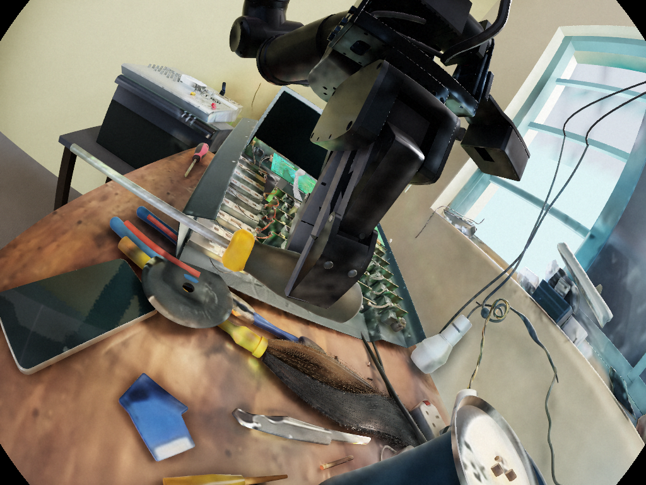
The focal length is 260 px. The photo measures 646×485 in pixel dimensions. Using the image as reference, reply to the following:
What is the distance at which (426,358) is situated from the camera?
1.335 feet

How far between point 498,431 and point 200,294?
0.987ft

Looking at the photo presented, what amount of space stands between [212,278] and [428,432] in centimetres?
34.8

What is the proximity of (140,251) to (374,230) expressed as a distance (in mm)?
243

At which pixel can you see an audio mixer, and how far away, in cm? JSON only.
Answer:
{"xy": [209, 100], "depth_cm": 75.8}

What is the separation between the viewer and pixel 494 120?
0.154m

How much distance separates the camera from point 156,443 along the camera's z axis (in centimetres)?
11.6

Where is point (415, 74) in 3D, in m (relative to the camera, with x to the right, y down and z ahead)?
(0.050, -0.091, 0.116)

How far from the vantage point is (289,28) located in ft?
1.072

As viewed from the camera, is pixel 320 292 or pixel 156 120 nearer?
pixel 320 292

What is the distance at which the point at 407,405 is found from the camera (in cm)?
32.4

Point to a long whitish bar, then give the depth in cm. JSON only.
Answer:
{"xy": [563, 247], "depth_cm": 31.9}

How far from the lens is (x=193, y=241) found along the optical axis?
0.283m

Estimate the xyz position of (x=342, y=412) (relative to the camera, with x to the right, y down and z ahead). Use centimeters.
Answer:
(2.1, 18.0, 23.7)

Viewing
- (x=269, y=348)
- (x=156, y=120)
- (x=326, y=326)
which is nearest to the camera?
(x=269, y=348)

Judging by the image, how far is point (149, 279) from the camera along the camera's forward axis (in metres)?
0.212

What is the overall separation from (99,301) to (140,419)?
10.6cm

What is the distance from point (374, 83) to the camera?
0.322 feet

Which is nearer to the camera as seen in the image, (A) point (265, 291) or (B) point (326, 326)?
(A) point (265, 291)

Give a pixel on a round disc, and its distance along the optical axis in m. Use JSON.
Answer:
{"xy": [164, 281], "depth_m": 0.224}

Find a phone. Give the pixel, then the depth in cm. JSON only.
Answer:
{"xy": [70, 311], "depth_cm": 13.6}
